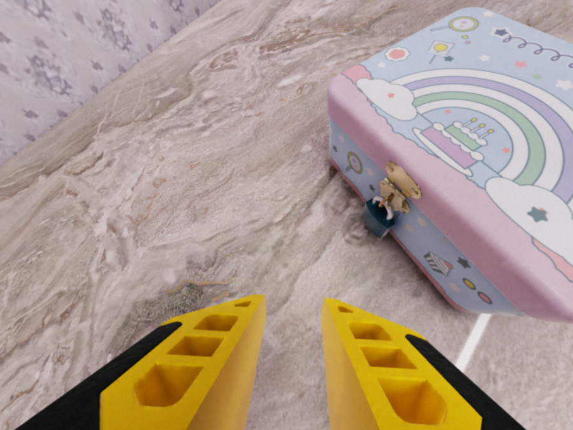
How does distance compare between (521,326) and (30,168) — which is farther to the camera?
(30,168)

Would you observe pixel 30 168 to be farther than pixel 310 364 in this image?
Yes

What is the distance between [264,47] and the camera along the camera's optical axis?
30.0 centimetres

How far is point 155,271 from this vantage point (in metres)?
0.189

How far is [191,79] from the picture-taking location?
0.302 metres

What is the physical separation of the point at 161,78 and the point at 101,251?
10.53 inches

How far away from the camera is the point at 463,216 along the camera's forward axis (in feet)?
0.277

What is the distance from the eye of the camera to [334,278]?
0.155 metres

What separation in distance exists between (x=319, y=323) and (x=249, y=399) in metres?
0.084

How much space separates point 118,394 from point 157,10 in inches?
20.43

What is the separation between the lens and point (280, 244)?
175 millimetres

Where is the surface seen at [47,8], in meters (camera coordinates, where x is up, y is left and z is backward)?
(0.263, 0.303, -0.277)

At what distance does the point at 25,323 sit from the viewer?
194 millimetres

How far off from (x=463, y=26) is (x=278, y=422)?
28.7 centimetres

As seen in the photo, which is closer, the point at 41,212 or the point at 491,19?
the point at 491,19

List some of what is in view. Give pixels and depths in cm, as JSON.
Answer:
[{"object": "dark teal padlock", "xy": [377, 215], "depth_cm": 14.1}]

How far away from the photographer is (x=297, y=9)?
326mm

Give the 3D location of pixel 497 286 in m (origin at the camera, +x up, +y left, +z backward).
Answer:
(-0.032, -0.095, -0.085)
